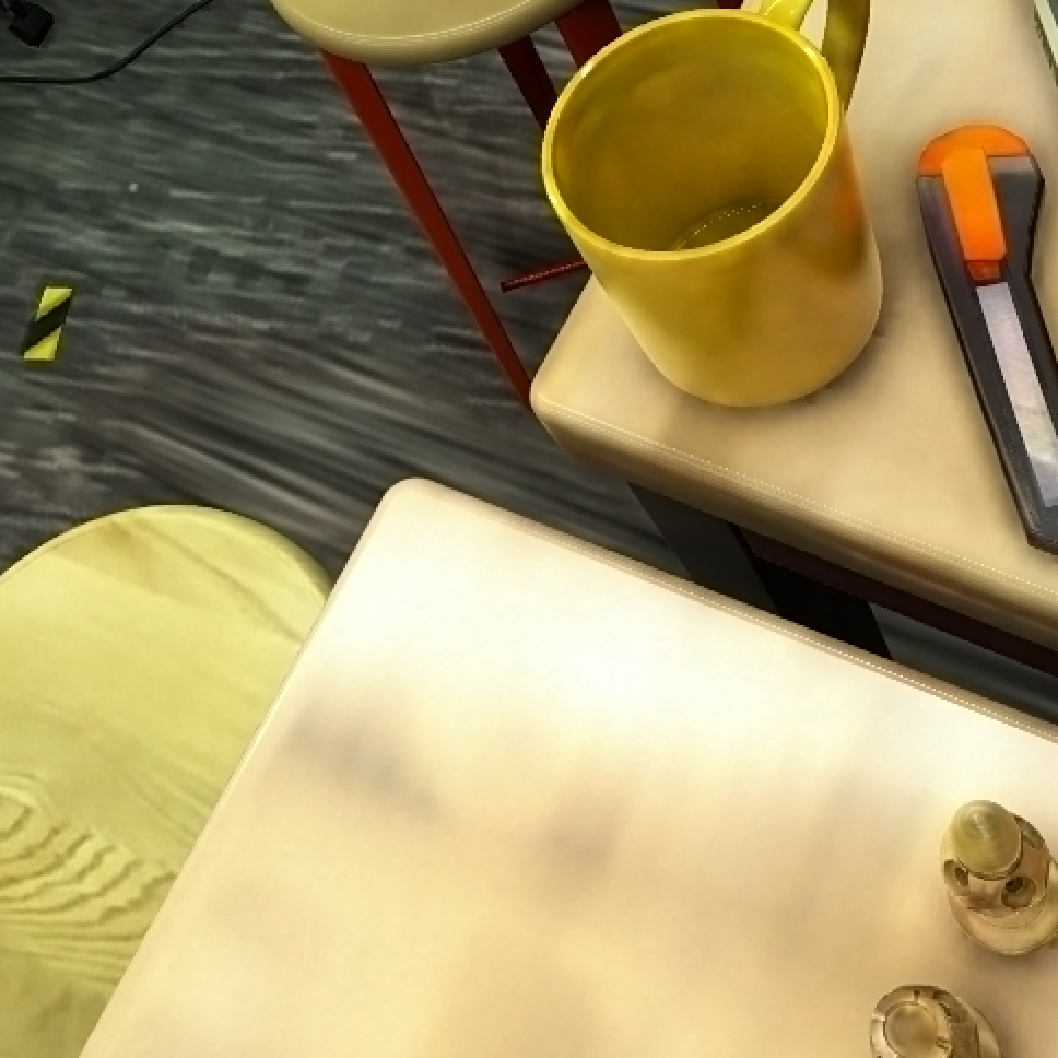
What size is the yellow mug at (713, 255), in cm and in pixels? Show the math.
Actual span ≈ 12.4 cm
Opposite edges: (702, 9), (720, 404)
Span in pixels = sqrt((720 - 702)^2 + (404 - 9)^2) = 395 px
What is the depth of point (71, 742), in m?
0.915
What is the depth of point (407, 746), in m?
0.497
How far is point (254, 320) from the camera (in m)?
1.907
